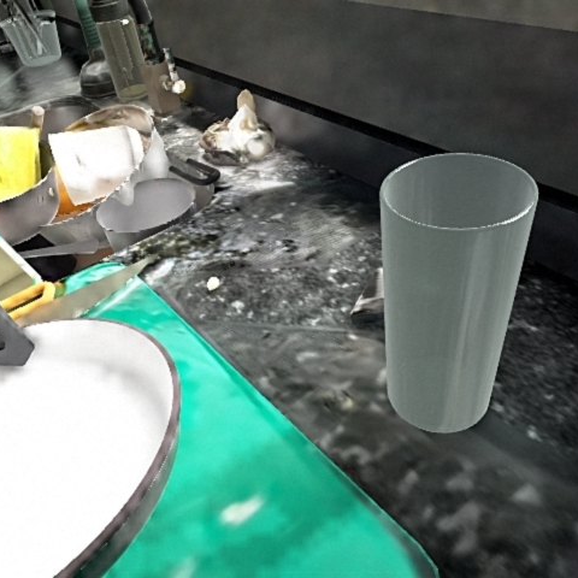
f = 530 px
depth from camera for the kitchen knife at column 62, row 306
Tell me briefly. The camera is 44.1 centimeters from the kitchen knife at column 62, row 306.
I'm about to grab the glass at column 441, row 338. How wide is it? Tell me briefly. I'd put it at 6.1 centimeters.
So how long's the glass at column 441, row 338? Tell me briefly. Estimated 15.3 centimeters.
